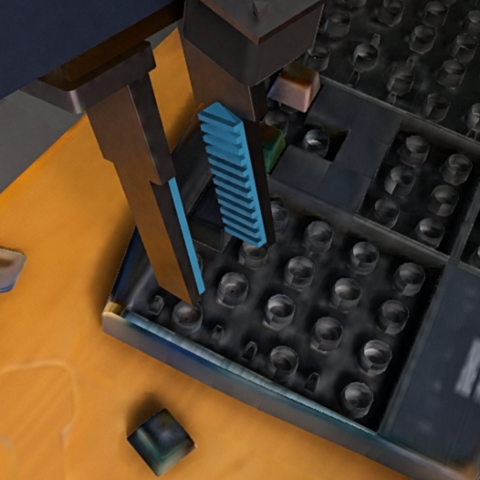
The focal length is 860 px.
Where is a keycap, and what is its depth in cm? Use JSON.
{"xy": [289, 87], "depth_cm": 36.1}
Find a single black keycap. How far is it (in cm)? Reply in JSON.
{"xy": [156, 443], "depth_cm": 29.1}
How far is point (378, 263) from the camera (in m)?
0.34
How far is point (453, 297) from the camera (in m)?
0.32
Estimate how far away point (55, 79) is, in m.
0.20
